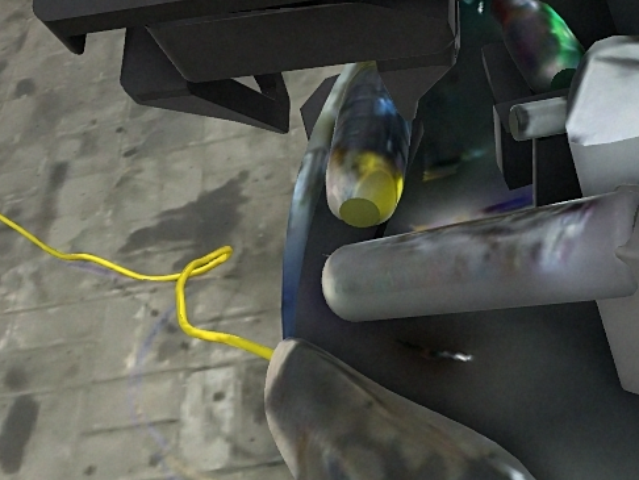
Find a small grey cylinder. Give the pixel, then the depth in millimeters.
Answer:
(521, 121), 223 millimeters

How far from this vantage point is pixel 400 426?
0.635ft

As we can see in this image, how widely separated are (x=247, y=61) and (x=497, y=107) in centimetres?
11.8

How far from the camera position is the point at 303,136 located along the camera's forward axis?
1623mm

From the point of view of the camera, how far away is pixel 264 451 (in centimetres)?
113.9

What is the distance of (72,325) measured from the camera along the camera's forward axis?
4.698ft

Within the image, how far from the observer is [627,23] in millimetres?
298

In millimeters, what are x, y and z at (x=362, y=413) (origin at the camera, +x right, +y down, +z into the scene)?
(13, 51, 199)

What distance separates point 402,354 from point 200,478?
1000 millimetres

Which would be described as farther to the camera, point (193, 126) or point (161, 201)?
point (193, 126)

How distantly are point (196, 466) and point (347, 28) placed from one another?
1.10 m

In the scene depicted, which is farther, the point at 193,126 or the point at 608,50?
the point at 193,126

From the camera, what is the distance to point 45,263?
1.58m

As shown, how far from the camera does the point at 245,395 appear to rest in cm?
121.8

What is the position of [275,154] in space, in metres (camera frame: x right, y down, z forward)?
(-0.099, -0.189, 1.608)

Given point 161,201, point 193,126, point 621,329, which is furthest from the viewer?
point 193,126

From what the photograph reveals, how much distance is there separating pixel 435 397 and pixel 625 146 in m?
0.10

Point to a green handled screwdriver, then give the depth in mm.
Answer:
(556, 53), 267 mm

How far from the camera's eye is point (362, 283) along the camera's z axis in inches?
8.77
